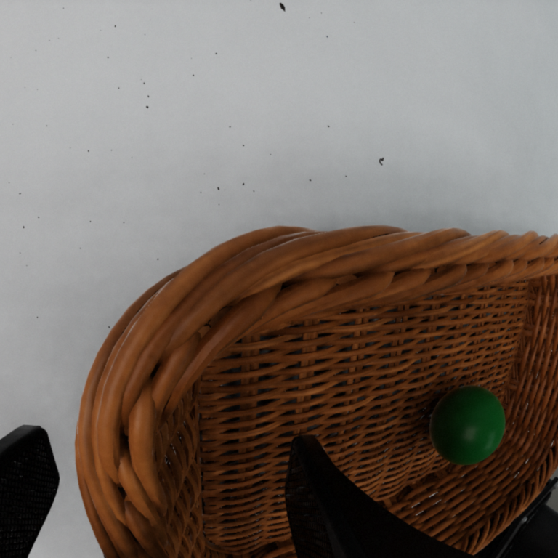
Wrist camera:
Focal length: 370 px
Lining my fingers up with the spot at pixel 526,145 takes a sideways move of 8.6 inches right.
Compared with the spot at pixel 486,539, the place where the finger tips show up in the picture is higher.
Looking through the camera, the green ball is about 5.7 inches away.
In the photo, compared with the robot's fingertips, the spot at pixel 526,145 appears higher.
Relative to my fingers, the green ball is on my right.
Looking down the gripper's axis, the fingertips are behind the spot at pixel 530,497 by 2.0 inches.
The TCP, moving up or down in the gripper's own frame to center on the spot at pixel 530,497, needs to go 4.7 inches down.
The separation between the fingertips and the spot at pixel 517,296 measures 9.2 inches.
